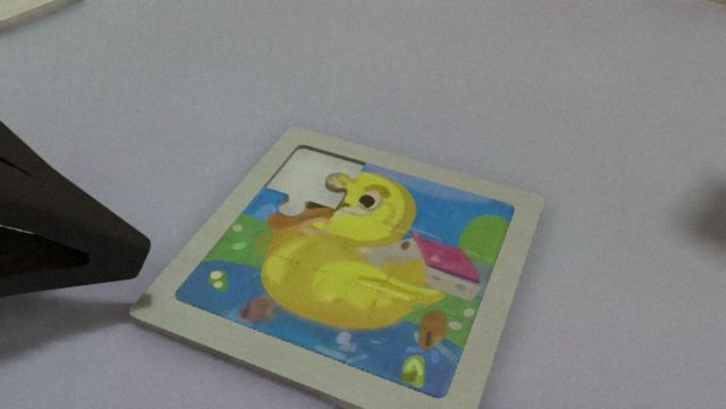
Q: please estimate depth for the point at x=703, y=2
1. 10.9 inches
2. 30.1 inches
3. 15.3 inches
4. 21.5 inches
A: 3.
Q: How far does the camera sit from the duck puzzle board at x=306, y=369?
1. 7.4 inches
2. 3.5 inches
A: 1.
Q: Find the distance between the point at x=542, y=300 and the duck puzzle board at x=306, y=369.
1. 5.1 inches
2. 2.0 inches
3. 3.2 inches
A: 3.
Q: How far does the point at x=542, y=300 lie from the point of view of this shot?
1. 1.3 inches
2. 8.5 inches
3. 4.5 inches
4. 2.4 inches
A: 2.
Q: depth of the point at x=689, y=282
1. 18.6 inches
2. 8.8 inches
A: 2.
